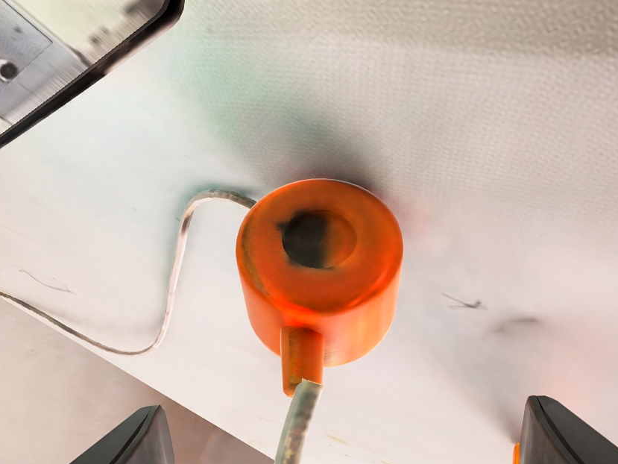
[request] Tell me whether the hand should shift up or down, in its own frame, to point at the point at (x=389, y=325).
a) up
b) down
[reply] b
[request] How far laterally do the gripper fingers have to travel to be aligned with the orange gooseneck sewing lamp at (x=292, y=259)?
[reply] 1.1 centimeters to the left
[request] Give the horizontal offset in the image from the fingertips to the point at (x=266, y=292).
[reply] 1.6 centimeters to the left
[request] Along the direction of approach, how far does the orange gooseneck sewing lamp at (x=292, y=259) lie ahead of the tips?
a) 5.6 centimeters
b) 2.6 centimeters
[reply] a
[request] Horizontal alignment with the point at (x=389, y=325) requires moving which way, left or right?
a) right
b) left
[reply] a
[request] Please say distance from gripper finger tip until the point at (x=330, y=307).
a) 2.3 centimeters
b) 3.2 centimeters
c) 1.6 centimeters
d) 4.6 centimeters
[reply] d
